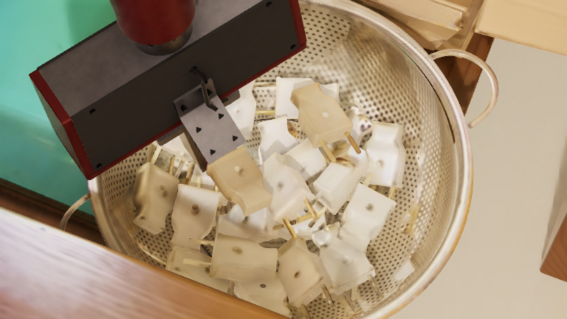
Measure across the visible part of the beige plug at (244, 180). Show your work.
Real size ≈ 2.9 cm
Edge pixels: (221, 193), (261, 172)
Size in the image = sqrt((261 - 221)^2 + (193 - 172)^2) = 45 px
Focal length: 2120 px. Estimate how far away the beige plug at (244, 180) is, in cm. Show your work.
Distance from the camera = focal length * real size / size in the image = 2120 * 2.9 / 45 = 136.6 cm
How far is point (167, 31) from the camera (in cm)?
120.4
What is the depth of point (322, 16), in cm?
141.0
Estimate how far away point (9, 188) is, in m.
1.430
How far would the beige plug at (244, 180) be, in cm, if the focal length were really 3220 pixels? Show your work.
Distance from the camera = focal length * real size / size in the image = 3220 * 2.9 / 45 = 207.5 cm
